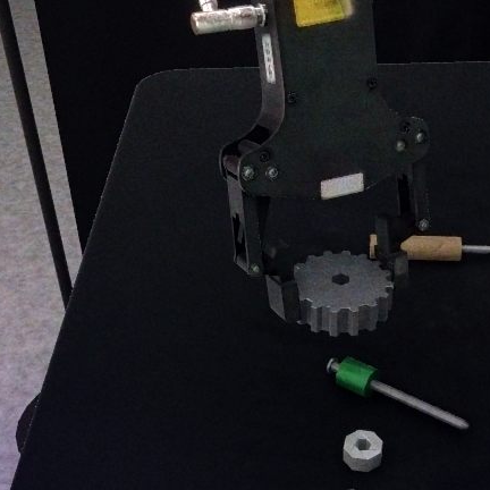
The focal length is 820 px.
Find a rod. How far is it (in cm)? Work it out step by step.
Position in the image: (361, 383)
Edges: (327, 363), (468, 426)
Apparent span = sqrt((468 - 327)^2 + (426 - 363)^2) = 154 px
True span ≈ 10.1 cm
Distance = focal length * true span / apparent span = 820 * 10.1 / 154 = 53.8 cm
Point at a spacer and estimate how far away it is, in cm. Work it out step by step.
Position in the image: (358, 445)
Edges: (362, 430), (362, 471)
Apparent span = 471 - 430 = 41 px
True span ≈ 2.5 cm
Distance = focal length * true span / apparent span = 820 * 2.5 / 41 = 50.0 cm
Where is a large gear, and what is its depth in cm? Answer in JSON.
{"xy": [340, 304], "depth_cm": 35.7}
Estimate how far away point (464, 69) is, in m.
0.990
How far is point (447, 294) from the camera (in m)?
0.622
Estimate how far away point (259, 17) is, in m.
0.321
